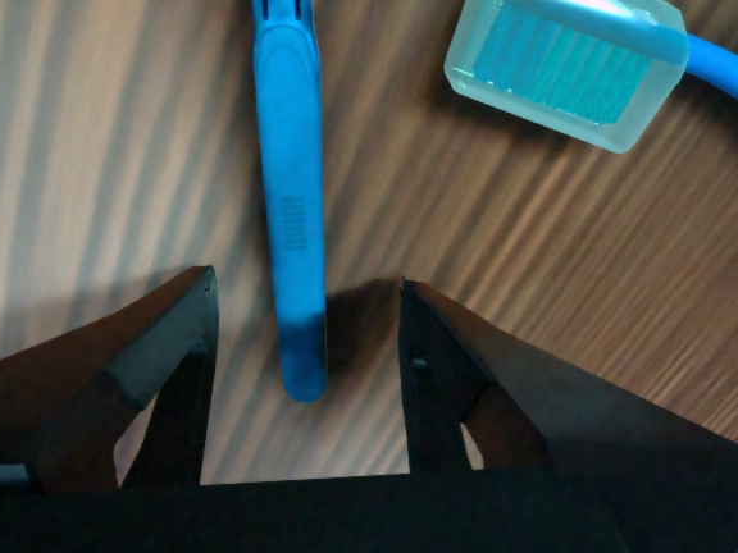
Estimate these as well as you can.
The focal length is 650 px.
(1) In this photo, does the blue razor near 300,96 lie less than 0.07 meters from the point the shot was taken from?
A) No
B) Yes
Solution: A
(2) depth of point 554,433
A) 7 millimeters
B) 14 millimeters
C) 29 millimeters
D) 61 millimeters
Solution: D
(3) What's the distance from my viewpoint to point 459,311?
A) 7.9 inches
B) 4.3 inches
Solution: B
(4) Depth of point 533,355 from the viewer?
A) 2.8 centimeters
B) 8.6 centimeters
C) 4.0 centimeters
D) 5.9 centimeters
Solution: B
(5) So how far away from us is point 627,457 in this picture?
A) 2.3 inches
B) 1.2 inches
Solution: A
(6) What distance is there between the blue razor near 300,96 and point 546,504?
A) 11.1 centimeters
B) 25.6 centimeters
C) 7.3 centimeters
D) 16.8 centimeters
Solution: C
